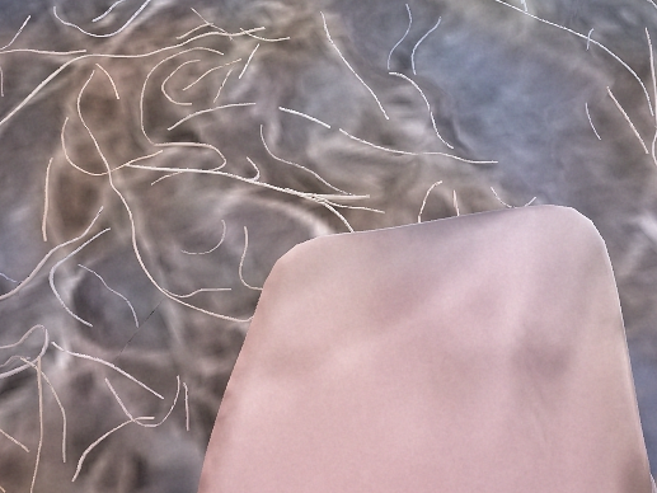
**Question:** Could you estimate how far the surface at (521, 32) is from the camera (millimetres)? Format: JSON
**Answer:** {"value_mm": 419}

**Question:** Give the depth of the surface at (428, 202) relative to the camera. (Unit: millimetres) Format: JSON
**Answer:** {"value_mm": 374}

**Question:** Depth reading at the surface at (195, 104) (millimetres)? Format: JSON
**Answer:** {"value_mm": 393}

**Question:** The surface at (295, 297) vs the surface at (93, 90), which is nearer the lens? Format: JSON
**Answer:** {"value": "surface at (295, 297)"}

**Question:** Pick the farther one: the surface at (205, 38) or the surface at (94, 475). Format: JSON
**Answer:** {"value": "surface at (205, 38)"}

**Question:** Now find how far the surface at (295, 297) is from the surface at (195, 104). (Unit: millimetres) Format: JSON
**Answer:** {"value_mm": 134}

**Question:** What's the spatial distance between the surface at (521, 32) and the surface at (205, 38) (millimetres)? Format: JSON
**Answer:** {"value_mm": 134}

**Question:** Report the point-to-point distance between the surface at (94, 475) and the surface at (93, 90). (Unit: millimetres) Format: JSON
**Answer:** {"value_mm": 158}

